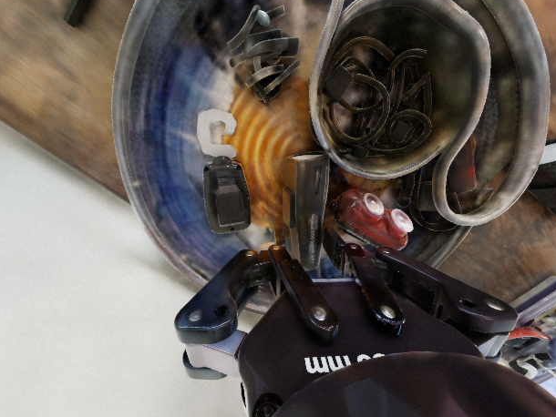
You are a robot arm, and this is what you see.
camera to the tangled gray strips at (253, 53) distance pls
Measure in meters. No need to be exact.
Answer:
Approx. 0.11m.
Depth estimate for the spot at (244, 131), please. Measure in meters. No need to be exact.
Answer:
Approx. 0.15m.
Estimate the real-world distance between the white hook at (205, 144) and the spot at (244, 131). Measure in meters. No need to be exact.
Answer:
Approx. 0.03m.
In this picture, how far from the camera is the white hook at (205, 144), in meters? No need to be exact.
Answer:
Approx. 0.14m.
